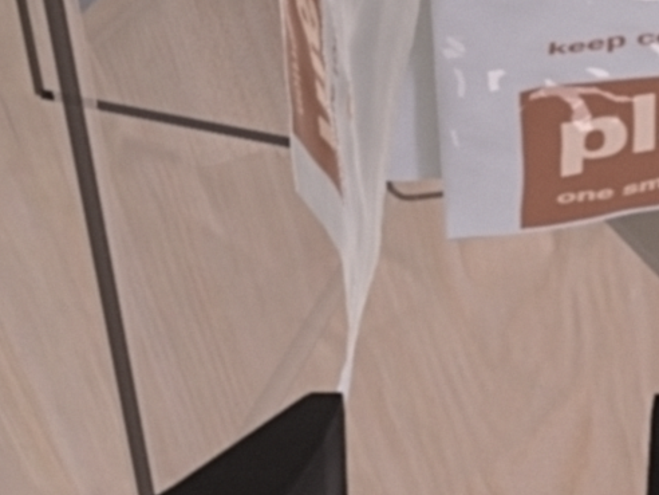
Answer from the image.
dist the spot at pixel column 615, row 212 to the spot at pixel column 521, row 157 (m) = 0.019
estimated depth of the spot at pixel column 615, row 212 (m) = 0.208
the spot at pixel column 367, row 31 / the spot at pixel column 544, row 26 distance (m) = 0.041
